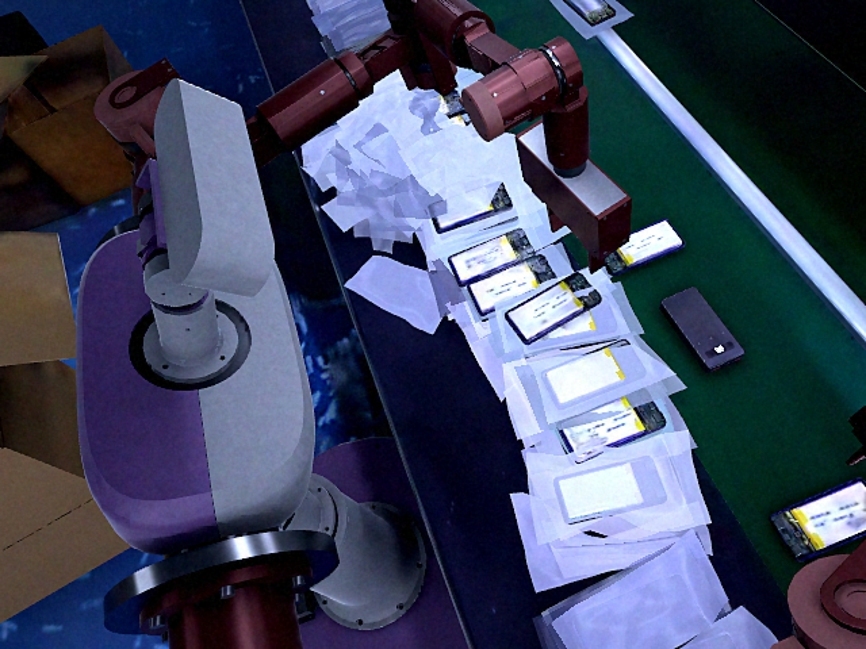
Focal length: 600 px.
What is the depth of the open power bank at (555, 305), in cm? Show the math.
Actual size ≈ 13.9 cm
Endpoints: (514, 330), (592, 285)
Size in pixels = sqrt((592 - 514)^2 + (330 - 285)^2) = 90 px
Depth = focal length * actual size / size in pixels = 600 * 13.9 / 90 = 92.7 cm
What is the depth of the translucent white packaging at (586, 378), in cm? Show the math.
Actual size ≈ 17.0 cm
Endpoints: (540, 393), (653, 358)
Size in pixels = sqrt((653 - 540)^2 + (393 - 358)^2) = 118 px
Depth = focal length * actual size / size in pixels = 600 * 17.0 / 118 = 86.4 cm
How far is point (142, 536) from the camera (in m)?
0.421
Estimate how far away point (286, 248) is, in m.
2.160
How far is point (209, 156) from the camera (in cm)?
34.6
